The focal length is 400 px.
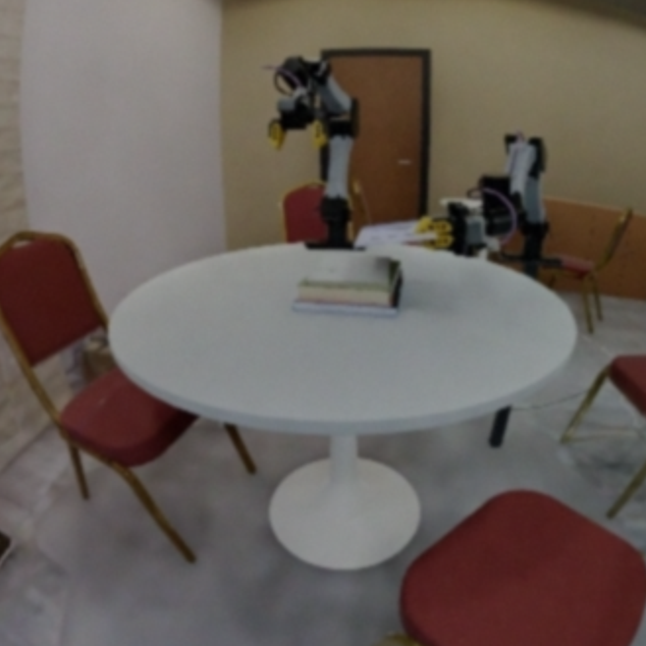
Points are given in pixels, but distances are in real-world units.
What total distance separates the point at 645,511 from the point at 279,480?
1.32 m

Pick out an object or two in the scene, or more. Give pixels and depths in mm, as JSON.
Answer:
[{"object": "white book", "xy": [348, 268], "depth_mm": 793}, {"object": "green book", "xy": [383, 295], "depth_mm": 683}, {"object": "chair", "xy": [122, 436], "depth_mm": 860}]

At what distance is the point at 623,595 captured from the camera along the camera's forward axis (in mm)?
402

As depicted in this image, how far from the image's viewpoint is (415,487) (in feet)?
4.04

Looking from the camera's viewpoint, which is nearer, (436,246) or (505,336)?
(505,336)

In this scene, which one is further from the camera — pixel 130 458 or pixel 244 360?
pixel 130 458

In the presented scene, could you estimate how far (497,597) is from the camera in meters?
0.46

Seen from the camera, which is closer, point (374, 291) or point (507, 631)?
point (507, 631)

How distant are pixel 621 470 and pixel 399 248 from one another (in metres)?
1.21

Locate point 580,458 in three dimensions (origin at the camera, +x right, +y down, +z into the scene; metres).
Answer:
(0.995, 0.524, 1.254)

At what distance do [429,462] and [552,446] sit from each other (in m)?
0.53

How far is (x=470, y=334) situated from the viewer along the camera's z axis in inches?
24.19

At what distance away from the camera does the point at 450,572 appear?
52.5 centimetres

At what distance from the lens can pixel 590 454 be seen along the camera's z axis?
1264 millimetres

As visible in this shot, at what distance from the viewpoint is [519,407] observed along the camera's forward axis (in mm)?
1608

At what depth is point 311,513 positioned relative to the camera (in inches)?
43.47

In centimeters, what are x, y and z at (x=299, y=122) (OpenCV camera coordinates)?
(-6.5, -49.2, 89.3)

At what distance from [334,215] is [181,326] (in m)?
0.64
